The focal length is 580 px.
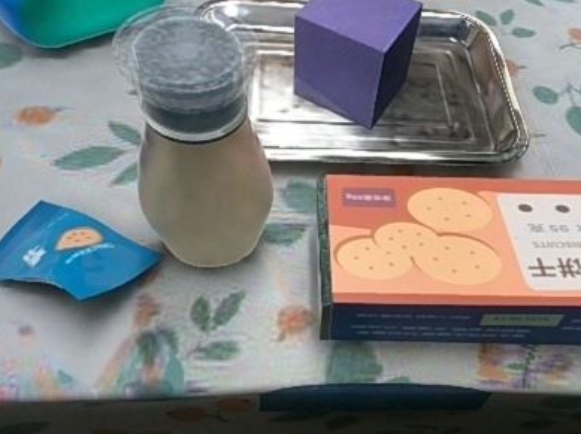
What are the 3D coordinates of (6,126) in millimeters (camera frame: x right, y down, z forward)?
(-192, -61, 428)

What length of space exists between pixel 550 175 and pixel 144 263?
294 millimetres

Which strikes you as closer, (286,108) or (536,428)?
(536,428)

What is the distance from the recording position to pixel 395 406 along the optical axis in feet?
1.094

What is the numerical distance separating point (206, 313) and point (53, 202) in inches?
5.09

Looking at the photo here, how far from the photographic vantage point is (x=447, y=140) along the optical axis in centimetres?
43.4

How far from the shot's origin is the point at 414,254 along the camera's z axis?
31.3 cm

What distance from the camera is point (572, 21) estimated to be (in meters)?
0.545

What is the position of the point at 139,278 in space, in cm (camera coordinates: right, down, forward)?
(-8.8, 3.7, 35.4)

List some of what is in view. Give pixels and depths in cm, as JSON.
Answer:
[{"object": "blue snack packet", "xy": [42, 255], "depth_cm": 33.6}, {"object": "beige bottle", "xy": [200, 194], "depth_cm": 29.9}, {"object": "purple cube", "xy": [353, 78], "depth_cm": 41.1}]

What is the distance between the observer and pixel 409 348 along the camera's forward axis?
1.077 feet

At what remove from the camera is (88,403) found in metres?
0.314

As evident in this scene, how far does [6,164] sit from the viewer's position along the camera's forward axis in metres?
0.407

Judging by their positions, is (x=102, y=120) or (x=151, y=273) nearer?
(x=151, y=273)

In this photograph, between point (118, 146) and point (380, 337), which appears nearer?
point (380, 337)

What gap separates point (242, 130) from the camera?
0.930 ft

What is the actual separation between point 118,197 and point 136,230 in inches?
1.18

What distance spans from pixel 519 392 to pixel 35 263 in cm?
28.1
